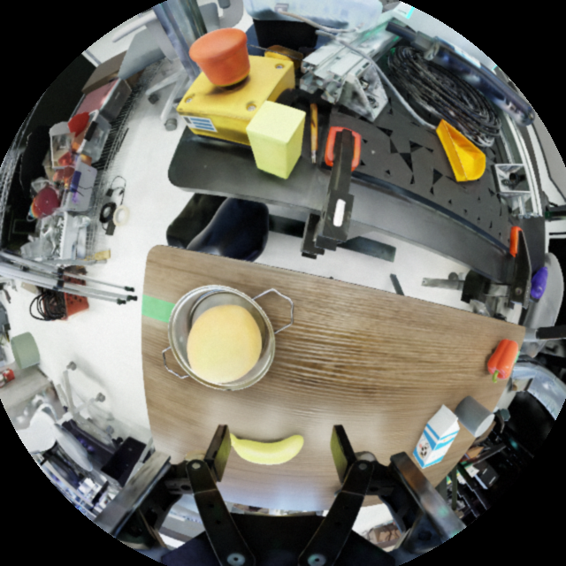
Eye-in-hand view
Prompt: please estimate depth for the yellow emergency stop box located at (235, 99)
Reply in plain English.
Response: Looking through the camera, the yellow emergency stop box located at (235, 99) is about 109 mm away.

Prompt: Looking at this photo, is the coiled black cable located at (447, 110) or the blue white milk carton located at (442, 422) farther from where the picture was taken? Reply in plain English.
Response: Between the blue white milk carton located at (442, 422) and the coiled black cable located at (447, 110), the one that lies farther from the camera is the blue white milk carton.

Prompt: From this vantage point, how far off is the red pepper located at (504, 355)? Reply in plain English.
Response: The red pepper located at (504, 355) has a depth from the camera of 172 mm.

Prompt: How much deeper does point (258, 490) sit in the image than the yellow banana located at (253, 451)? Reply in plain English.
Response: From the camera, point (258, 490) is more distant than the yellow banana located at (253, 451) by 38 mm.

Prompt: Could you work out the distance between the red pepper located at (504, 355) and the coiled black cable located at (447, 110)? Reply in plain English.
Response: As the crow flies, the red pepper located at (504, 355) to the coiled black cable located at (447, 110) is 330 mm.

